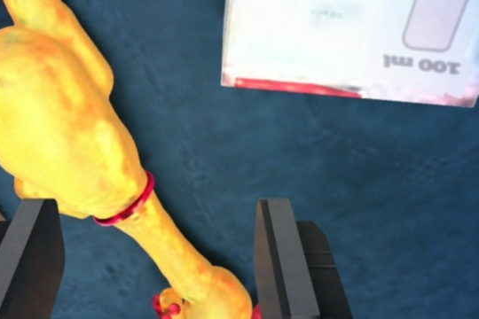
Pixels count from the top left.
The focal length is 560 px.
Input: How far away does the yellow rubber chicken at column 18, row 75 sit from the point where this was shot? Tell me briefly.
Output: Estimated at 251 mm.
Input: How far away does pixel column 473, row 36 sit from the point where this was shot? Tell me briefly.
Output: Estimated at 207 mm.
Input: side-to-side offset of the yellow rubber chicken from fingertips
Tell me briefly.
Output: Approximately 70 mm left.
